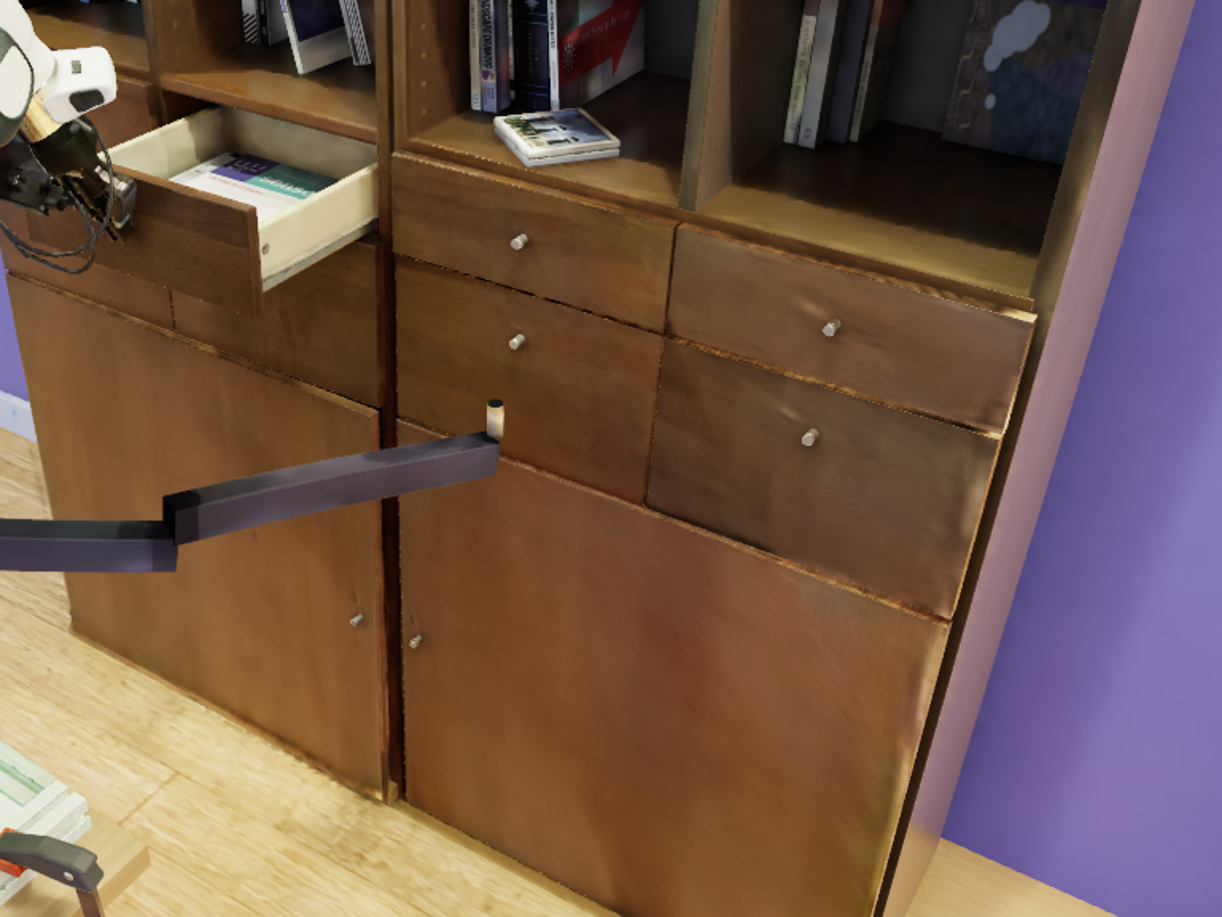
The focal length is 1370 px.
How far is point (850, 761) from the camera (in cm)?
156.9
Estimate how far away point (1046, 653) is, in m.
1.845
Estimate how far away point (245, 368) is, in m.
1.833
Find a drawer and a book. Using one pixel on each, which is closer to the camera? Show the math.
Drawer: pixel (871, 312), depth ≈ 129.8 cm
Book: pixel (818, 126), depth ≈ 149.9 cm
Depths: 129.8 < 149.9
Closer: drawer
